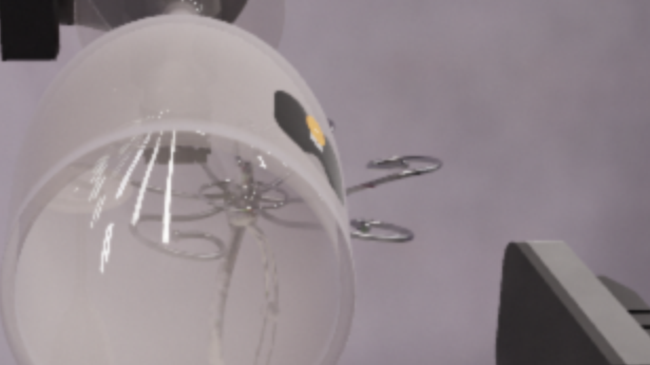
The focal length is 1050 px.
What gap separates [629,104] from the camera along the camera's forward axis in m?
0.960

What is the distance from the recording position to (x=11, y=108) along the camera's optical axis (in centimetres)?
87.2

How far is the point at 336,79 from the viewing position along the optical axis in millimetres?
909

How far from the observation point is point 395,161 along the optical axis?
2.291ft

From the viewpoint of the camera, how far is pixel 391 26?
902 millimetres

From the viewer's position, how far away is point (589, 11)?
0.926 metres

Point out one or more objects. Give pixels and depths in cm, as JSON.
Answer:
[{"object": "clear wine glass", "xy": [159, 188], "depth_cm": 23.3}, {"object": "wine glass rack", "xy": [435, 165], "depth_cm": 66.0}]

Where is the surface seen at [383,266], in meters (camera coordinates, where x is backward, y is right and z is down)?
(-0.975, 0.052, 0.077)

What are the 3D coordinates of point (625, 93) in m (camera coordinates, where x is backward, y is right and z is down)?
(-0.956, 0.261, -0.078)

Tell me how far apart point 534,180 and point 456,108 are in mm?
102

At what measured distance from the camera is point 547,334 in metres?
0.132

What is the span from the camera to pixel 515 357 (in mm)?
145
